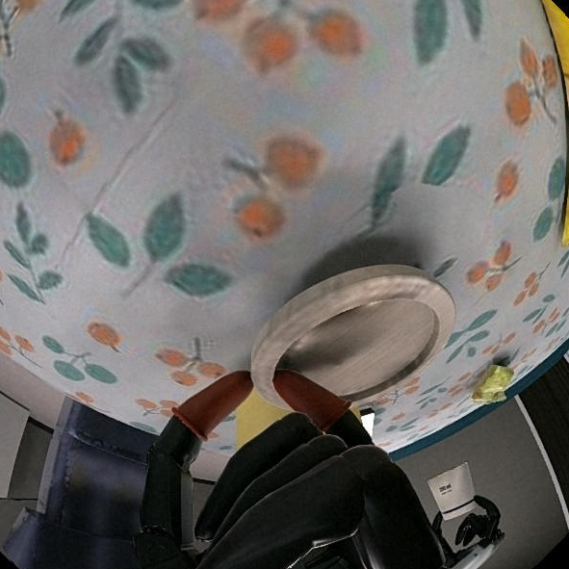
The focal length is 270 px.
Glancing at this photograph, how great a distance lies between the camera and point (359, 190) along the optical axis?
0.12 metres

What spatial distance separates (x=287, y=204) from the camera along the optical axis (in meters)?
0.12

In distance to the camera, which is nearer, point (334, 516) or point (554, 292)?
point (334, 516)

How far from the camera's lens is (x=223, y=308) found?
152mm

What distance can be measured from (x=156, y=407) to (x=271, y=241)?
213 mm

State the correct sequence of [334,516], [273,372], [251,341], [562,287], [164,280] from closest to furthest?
[334,516]
[273,372]
[164,280]
[251,341]
[562,287]

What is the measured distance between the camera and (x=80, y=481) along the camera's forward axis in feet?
0.81

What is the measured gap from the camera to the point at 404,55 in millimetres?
76

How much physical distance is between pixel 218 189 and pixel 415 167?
0.306 ft

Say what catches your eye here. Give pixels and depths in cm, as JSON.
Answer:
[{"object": "crumpled yellow-green wrapper", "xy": [498, 375], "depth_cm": 25.8}, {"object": "white paper cup", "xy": [460, 491], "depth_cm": 23.8}, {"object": "round coaster", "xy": [359, 333], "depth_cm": 11.2}]

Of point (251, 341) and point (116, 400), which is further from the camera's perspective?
point (116, 400)

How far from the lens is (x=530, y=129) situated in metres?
0.10

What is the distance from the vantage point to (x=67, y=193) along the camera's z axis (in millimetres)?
94

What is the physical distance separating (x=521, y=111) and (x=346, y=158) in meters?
0.12

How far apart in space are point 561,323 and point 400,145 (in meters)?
0.48

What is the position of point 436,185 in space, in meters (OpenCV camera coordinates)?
(0.079, -0.050, 0.118)

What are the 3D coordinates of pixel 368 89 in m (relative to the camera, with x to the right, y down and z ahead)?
(0.035, -0.080, 0.086)

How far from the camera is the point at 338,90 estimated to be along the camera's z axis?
8.6cm
